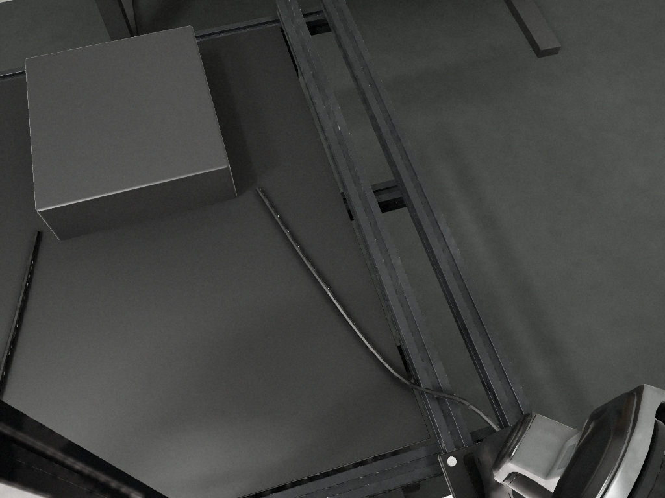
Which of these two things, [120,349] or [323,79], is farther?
[323,79]

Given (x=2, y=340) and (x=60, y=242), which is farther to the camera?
(x=60, y=242)

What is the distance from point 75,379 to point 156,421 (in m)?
0.108

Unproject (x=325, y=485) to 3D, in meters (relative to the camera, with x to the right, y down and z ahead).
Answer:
(-0.008, 0.245, 0.637)

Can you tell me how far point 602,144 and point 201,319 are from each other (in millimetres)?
1484

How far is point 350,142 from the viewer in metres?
0.820

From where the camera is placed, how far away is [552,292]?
156.7 centimetres

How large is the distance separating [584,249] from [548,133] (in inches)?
15.67

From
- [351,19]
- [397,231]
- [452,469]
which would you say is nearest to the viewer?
[452,469]

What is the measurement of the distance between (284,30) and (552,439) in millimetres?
746

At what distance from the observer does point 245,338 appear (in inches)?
27.96

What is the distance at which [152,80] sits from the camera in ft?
2.675

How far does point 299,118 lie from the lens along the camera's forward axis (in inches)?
34.35

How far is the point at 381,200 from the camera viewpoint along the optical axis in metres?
0.810

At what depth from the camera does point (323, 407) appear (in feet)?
2.199

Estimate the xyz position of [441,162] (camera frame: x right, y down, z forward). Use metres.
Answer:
(0.313, -0.250, 1.771)

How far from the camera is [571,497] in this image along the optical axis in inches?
8.79
